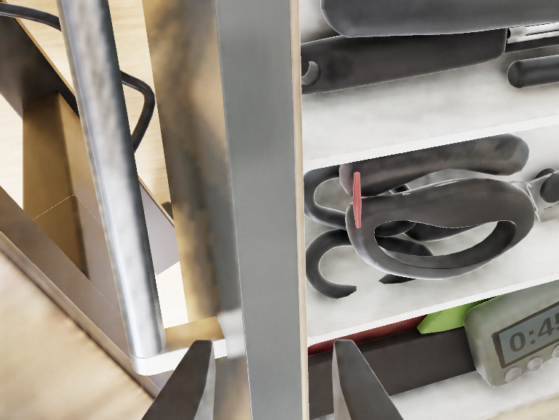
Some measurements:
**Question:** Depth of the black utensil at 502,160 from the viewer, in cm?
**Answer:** 29.7 cm

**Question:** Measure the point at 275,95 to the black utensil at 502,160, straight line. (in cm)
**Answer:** 17.4 cm

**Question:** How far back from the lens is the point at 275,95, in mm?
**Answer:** 161 mm

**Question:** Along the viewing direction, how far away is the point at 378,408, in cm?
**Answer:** 11.5 cm

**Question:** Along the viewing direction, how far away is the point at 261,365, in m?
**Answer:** 0.204 m

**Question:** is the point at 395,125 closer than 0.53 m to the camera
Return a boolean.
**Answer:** True

